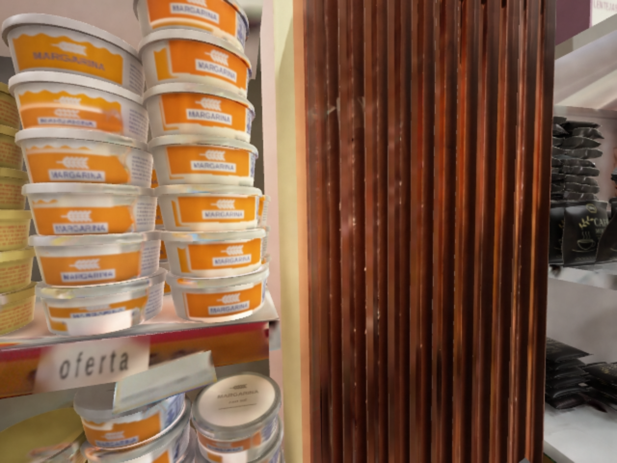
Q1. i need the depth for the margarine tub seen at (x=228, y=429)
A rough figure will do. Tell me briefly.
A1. About 32 cm from the camera.

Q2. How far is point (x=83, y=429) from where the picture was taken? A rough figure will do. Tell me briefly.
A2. Depth: 31 cm.

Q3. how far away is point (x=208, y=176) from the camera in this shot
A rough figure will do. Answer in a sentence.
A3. It's 28 cm away.

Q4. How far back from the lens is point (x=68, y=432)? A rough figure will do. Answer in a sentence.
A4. It's about 31 cm away.

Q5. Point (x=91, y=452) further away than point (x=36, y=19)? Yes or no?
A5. yes

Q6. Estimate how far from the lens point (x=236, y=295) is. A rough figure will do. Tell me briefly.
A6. About 30 cm from the camera.

